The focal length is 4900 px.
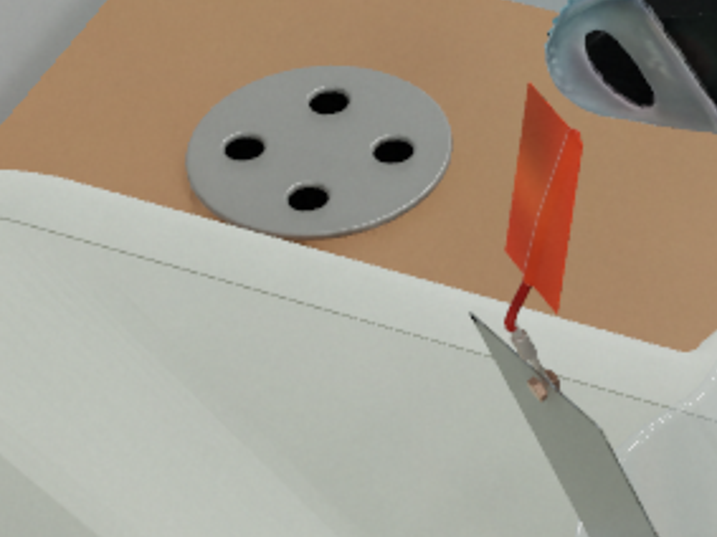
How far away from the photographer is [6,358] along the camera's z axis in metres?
1.055

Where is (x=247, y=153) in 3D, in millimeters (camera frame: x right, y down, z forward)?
(-33, -34, 1461)

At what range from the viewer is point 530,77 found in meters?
1.479

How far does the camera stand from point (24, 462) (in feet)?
3.378

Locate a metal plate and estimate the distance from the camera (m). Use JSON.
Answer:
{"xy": [591, 497], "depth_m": 0.844}

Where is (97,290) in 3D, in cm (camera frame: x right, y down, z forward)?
(-5.7, 0.5, 106.9)

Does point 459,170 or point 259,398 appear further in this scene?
point 459,170

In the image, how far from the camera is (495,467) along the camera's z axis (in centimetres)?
101.6

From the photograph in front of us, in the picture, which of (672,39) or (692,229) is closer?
(672,39)

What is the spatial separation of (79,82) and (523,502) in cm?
51.5

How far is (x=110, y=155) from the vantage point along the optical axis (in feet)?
4.818

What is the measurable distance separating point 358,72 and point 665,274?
0.436 feet

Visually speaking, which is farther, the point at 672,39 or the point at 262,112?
the point at 262,112

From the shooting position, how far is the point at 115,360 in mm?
1051

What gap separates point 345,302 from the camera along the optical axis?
3.476ft

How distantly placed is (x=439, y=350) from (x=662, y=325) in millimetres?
351

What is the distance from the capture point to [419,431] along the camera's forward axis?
1.026m

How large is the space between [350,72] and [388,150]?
0.038 m
